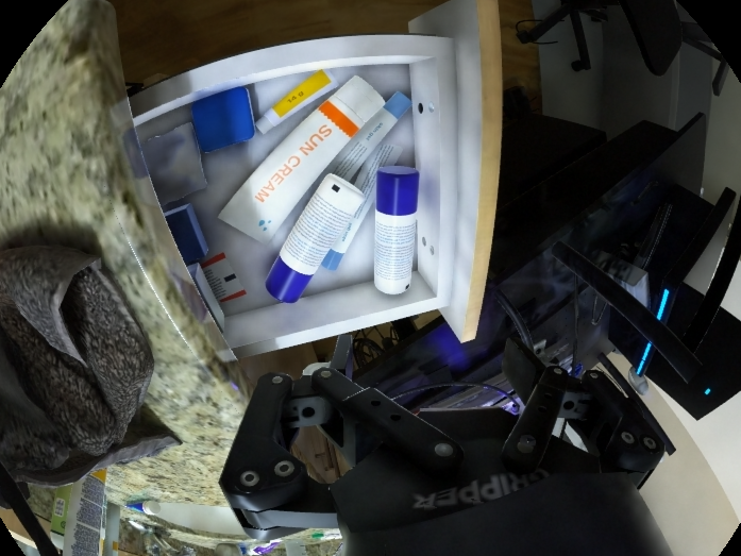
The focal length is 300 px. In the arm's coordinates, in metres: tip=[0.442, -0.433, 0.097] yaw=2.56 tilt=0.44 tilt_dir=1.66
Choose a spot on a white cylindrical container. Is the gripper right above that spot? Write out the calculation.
White cylindrical container: at (330, 211)
Going straight down, the gripper lands at: (366, 234)
Gap right in the picture ≈ -0.039 m
Gap up in the picture ≈ 0.041 m
Picture right, in the arm's axes = (cos(yaw), sin(yaw)) = (cos(2.56), sin(2.56)) = (-0.836, 0.549)
Picture up, in the arm's axes = (-sin(yaw), cos(yaw)) = (-0.549, -0.836)
Move = gap right × picture right + gap up × picture up = -0.039 × (-0.836, 0.549) + 0.041 × (-0.549, -0.836) = (0.010, -0.056) m
New position = tip + move = (0.442, -0.433) + (0.010, -0.056) = (0.452, -0.489) m
Distance to move = √(0.010² + (-0.056)²) = 0.057 m
Lined up (within 0.02 m)? 0.057 ≥ 0.02, so no
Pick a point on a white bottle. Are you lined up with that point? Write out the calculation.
White bottle: at (391, 279)
Going straight down, the gripper lands at: (366, 234)
Gap right in the picture ≈ 0.015 m
Gap up in the picture ≈ -0.031 m
Picture right, in the arm's axes = (cos(yaw), sin(yaw)) = (cos(2.56), sin(2.56)) = (-0.836, 0.549)
Picture up, in the arm's axes = (-sin(yaw), cos(yaw)) = (-0.549, -0.836)
Move = gap right × picture right + gap up × picture up = 0.015 × (-0.836, 0.549) + (-0.031) × (-0.549, -0.836) = (0.004, 0.034) m
New position = tip + move = (0.442, -0.433) + (0.004, 0.034) = (0.446, -0.399) m
Distance to move = √(0.004² + 0.034²) = 0.034 m
Lined up (within 0.02 m)? 0.034 ≥ 0.02, so no
